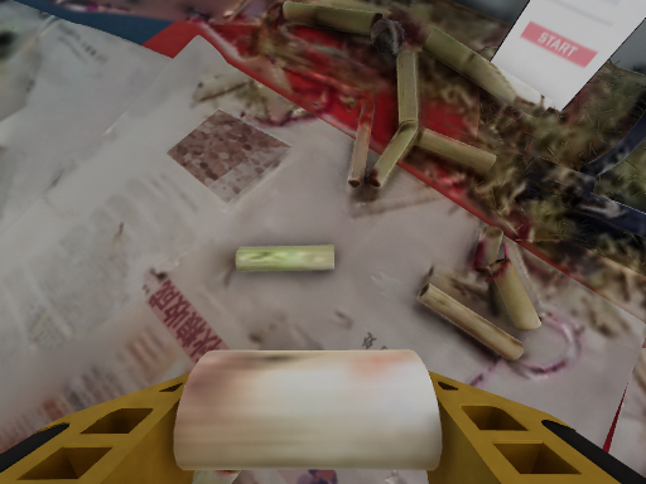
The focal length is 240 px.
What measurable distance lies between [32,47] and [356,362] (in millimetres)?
429

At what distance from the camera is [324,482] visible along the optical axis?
5.68 inches

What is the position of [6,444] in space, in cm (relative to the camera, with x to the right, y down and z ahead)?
(-20.1, 12.9, 15.3)

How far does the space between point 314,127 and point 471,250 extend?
0.537 ft

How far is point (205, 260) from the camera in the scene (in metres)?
0.18

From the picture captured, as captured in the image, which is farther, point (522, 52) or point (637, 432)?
point (522, 52)

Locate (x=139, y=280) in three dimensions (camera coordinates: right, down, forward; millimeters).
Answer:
(-137, 29, 180)

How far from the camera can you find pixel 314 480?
0.14 metres

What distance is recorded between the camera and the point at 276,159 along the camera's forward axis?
0.675ft

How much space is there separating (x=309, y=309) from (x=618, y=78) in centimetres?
34.3

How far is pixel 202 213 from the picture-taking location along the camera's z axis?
19.3 cm

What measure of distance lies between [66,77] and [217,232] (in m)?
0.23

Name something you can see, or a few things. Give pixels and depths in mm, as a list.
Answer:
- reed tubes [514, 286]: 155 mm
- green reed tube [294, 253]: 165 mm
- fat reed tube [356, 424]: 60 mm

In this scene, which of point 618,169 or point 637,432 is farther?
point 618,169

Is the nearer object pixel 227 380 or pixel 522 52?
pixel 227 380

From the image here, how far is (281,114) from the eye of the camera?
21.9cm

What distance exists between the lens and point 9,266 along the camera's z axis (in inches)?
7.27

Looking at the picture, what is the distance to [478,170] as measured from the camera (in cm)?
19.7
